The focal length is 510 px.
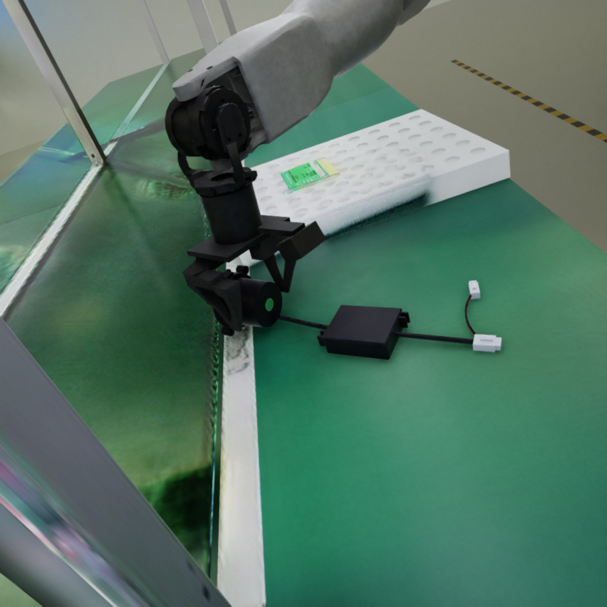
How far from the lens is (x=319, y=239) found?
1.684 ft

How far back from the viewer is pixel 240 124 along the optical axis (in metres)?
0.493

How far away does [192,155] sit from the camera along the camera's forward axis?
20.52 inches

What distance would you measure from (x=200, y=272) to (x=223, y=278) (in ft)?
0.095

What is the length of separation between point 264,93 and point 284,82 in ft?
0.090

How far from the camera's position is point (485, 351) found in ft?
1.618

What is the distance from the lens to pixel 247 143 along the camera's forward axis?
51.1cm

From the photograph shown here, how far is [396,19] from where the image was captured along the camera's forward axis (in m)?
0.629

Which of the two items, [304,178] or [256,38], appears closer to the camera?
[256,38]

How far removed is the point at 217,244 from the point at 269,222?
6.3 centimetres

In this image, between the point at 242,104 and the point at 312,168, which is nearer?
the point at 242,104

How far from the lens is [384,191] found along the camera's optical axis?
0.744 meters

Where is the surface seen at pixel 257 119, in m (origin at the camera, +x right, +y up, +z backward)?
(-0.053, 0.214, -0.592)

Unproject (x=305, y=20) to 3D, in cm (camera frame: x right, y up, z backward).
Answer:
(0.2, 29.0, -52.2)

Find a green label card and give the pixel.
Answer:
[312,169]

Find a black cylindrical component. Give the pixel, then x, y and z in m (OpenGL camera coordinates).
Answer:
(264, 307), at (-0.045, -0.005, -0.596)

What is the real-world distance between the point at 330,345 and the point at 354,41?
0.344 metres

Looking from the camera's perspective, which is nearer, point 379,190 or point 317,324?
point 317,324

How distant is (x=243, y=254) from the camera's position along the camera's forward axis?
2.465ft
